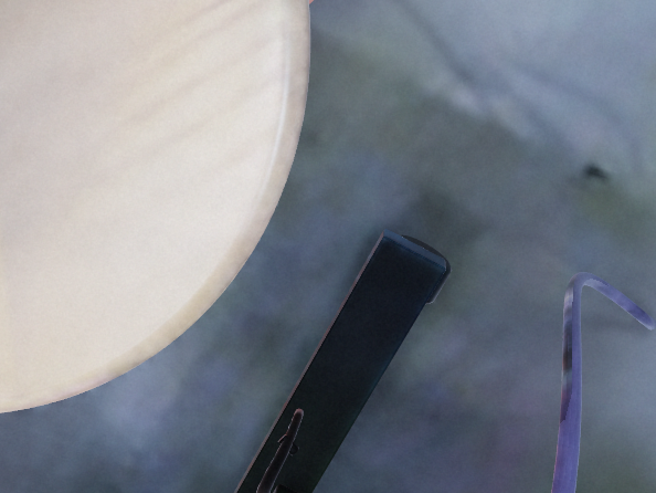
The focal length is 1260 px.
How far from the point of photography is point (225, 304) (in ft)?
3.991

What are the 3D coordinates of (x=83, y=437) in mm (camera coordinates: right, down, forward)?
(-250, 195, 1273)

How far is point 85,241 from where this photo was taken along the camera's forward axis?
51.3 centimetres

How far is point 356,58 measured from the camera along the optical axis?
113.4cm

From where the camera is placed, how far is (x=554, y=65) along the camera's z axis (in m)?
1.124

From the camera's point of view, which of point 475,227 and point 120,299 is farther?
point 475,227

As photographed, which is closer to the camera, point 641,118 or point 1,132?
point 1,132

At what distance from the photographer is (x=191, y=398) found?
125.0cm

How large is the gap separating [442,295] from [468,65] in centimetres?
21.9

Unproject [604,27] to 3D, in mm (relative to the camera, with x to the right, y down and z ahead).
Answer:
(241, -191, 1111)

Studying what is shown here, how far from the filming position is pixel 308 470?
45.28 inches

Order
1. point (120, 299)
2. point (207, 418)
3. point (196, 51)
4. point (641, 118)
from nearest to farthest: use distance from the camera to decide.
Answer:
1. point (196, 51)
2. point (120, 299)
3. point (641, 118)
4. point (207, 418)

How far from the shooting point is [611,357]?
1.205 meters

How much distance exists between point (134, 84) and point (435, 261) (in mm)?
623

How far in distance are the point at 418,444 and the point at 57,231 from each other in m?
0.789

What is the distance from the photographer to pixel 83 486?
129.1 centimetres

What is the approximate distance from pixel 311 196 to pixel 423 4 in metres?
0.202

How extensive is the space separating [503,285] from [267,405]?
262mm

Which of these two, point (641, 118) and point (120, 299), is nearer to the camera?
point (120, 299)

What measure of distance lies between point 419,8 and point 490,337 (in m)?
0.319

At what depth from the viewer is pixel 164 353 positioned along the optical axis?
1.237 meters

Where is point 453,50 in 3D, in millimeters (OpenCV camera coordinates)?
(111, -174, 1126)

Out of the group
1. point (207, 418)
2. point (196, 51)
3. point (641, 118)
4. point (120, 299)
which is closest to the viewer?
point (196, 51)
